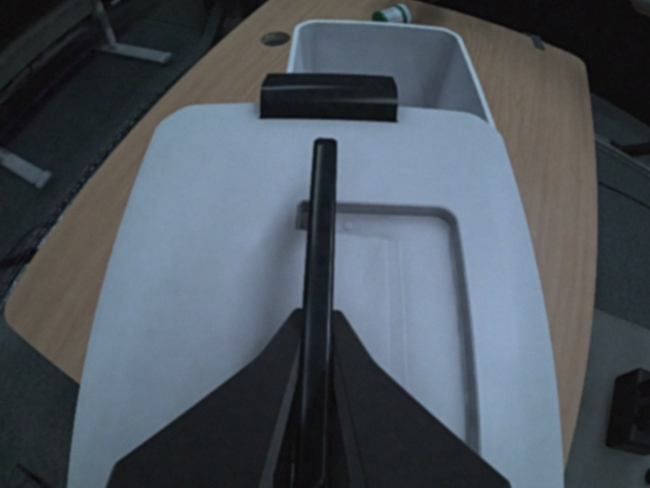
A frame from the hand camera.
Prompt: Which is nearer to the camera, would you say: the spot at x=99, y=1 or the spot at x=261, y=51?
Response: the spot at x=261, y=51

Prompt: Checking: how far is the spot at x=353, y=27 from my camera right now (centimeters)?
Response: 38.2 cm

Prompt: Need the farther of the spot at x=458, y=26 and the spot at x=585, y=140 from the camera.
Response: the spot at x=458, y=26

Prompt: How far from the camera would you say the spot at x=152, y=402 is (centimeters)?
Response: 11.9 cm

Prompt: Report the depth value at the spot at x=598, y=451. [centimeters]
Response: 59.7 cm

